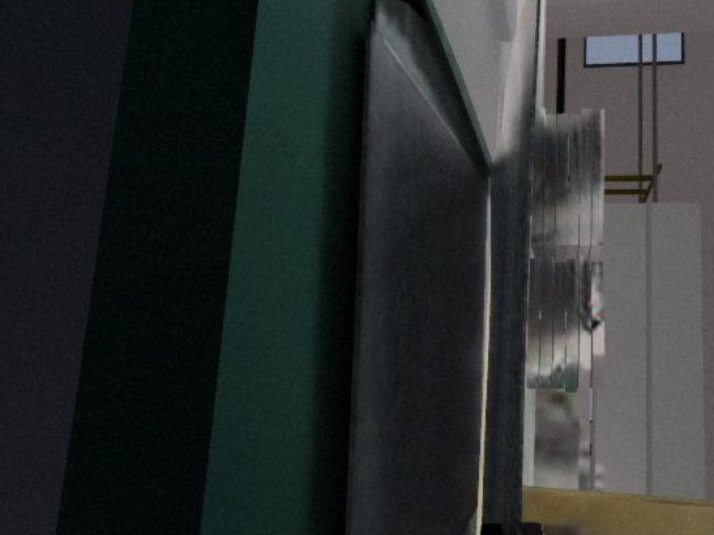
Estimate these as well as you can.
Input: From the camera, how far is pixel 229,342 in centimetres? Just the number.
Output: 11.5
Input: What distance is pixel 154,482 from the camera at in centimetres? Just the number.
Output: 11.3
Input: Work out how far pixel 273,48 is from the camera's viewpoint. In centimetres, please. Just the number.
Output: 12.9
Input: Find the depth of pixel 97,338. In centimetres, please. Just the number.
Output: 12.2
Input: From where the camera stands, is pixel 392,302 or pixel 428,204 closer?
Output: pixel 392,302
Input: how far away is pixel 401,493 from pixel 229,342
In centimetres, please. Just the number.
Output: 12.1
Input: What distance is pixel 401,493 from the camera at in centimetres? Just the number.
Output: 20.7
